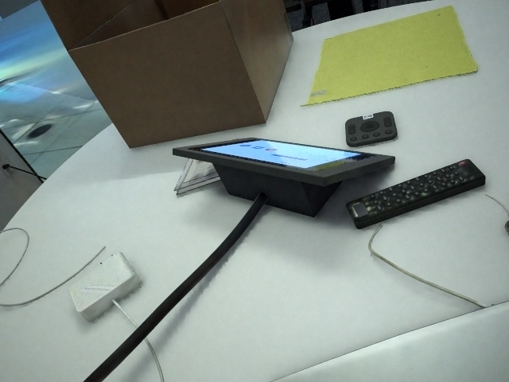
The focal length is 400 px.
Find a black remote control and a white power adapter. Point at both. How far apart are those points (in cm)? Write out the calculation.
Black remote control: at (456, 179), depth ≈ 53.4 cm
White power adapter: at (94, 292), depth ≈ 59.2 cm
Difference in the image plane ≈ 52.9 cm
Depth difference = 59.2 − 53.4 = 5.8 cm
Straight-line distance = √(difference in the image plane² + depth difference²) = √(52.9² + 5.8²) = 53.2 cm
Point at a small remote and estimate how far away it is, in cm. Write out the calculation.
Position in the image: (364, 127)
Edge pixels: (345, 133), (395, 124)
Span in the image = √((395 − 345)² + (133 − 124)²) = 51 px
Actual span ≈ 8.5 cm
Distance = focal length × actual span / span in the image = 400 × 8.5 / 51 = 66.7 cm
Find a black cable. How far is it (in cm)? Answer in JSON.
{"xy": [126, 344], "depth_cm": 47.4}
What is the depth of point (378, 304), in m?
0.45
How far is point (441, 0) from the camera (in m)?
1.05
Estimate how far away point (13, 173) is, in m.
2.13
